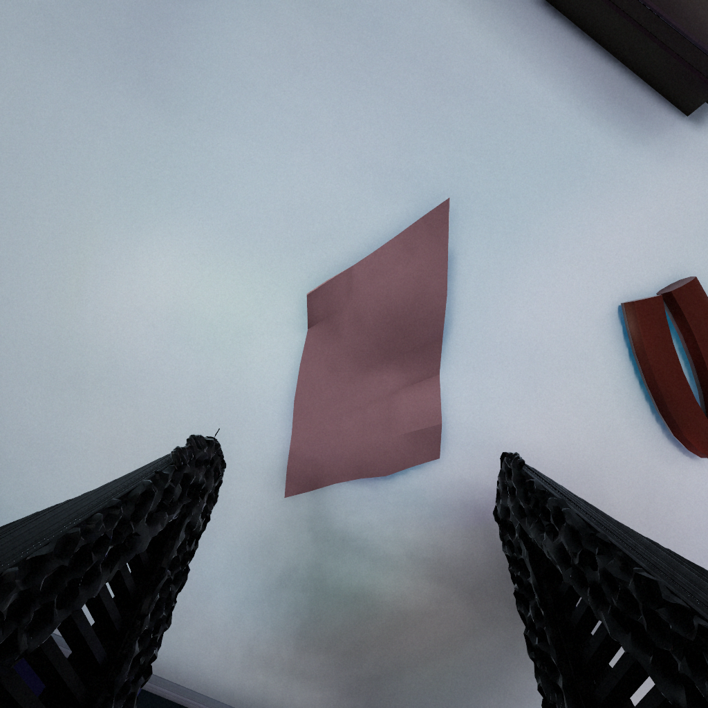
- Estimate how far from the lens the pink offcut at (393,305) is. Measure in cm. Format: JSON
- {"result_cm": 13.4}
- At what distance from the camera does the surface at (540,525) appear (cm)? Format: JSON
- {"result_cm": 7.2}
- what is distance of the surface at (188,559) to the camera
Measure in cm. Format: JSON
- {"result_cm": 8.2}
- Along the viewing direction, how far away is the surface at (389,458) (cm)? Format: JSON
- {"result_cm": 14.6}
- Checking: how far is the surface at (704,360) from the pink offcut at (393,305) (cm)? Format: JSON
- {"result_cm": 13.7}
